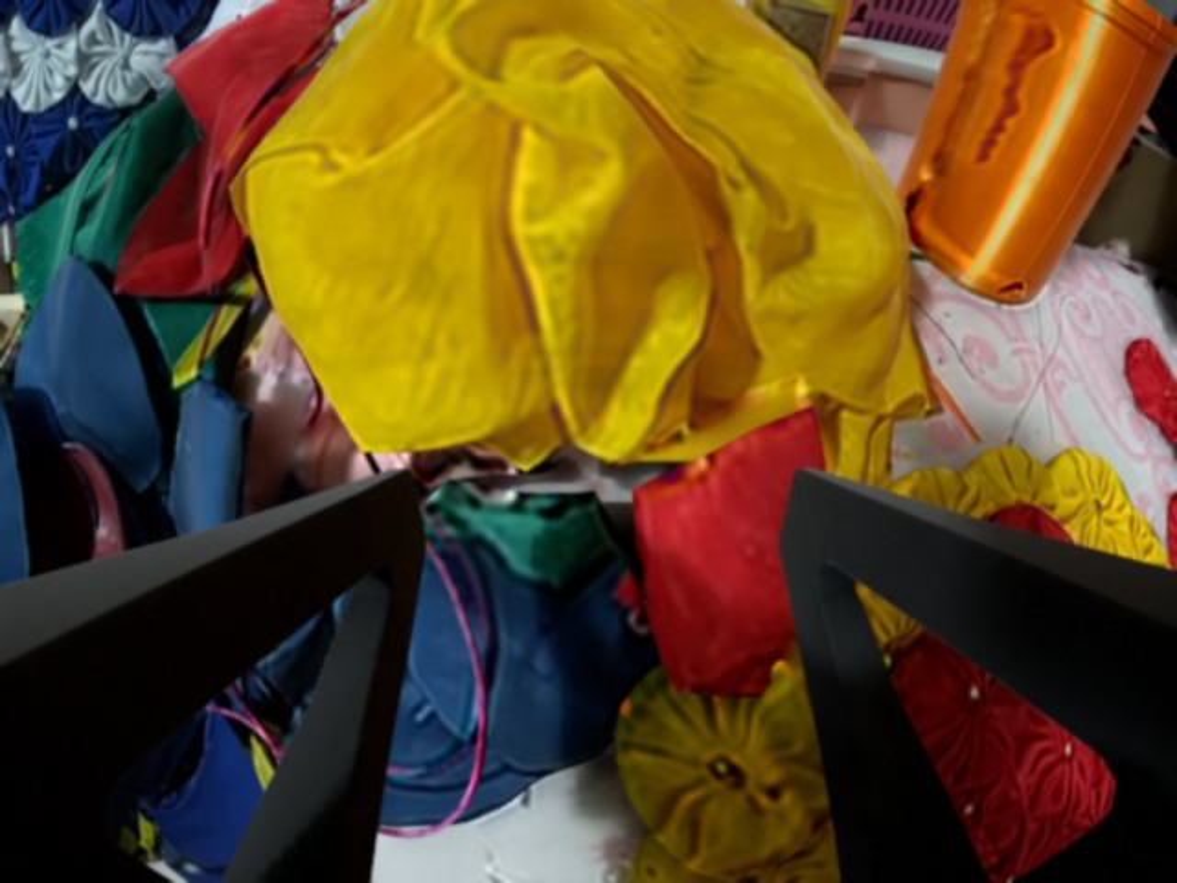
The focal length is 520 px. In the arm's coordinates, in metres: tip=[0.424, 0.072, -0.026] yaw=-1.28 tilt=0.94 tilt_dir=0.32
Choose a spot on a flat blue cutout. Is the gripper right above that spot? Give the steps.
Flat blue cutout: at (65, 365)
Going straight down, the gripper lands at: (606, 563)
Gap right in the image ≈ -0.166 m
Gap up in the image ≈ 0.044 m
Image right, in the arm's axes = (cos(yaw), sin(yaw)) = (cos(-1.28), sin(-1.28)) = (0.287, -0.958)
Image up, in the arm's axes = (-sin(yaw), cos(yaw)) = (0.958, 0.287)
Move = gap right · image right + gap up · image up = -0.166 · (0.287, -0.958) + 0.044 · (0.958, 0.287) = (-0.005, 0.172) m
New position = tip + move = (0.424, 0.072) + (-0.005, 0.172) = (0.419, 0.244) m
Length of the move = √((-0.005)² + 0.172²) = 0.172 m
Lined up (within 0.02 m)? 0.172 ≥ 0.02, so no
